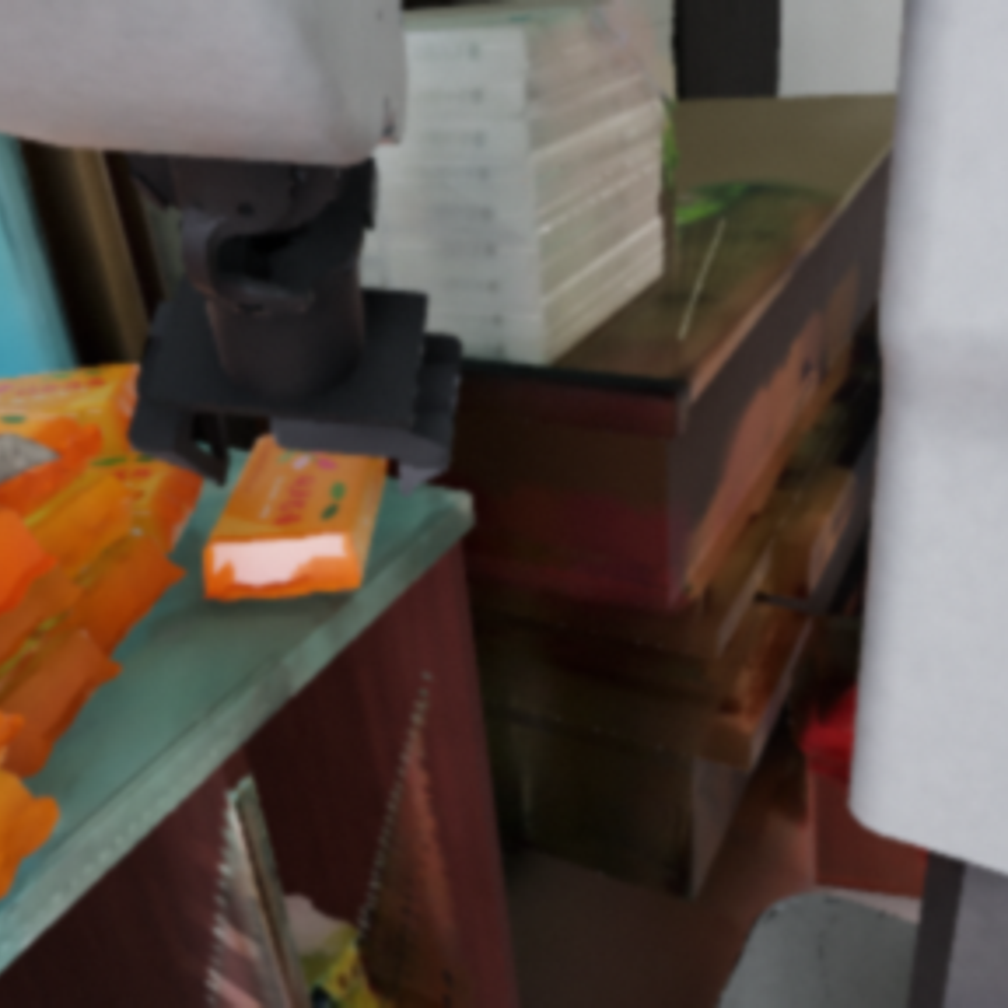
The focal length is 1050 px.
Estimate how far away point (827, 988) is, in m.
0.65
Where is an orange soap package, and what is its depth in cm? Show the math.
Location: (309, 502)
Endpoints: (224, 513), (370, 544)
Apparent size = sqrt((370 - 224)^2 + (544 - 513)^2) = 149 px
Real size: about 6.5 cm
Distance = focal length * real size / apparent size = 1050 * 6.5 / 149 = 45.8 cm
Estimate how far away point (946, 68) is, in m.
0.16
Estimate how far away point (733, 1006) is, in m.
0.65
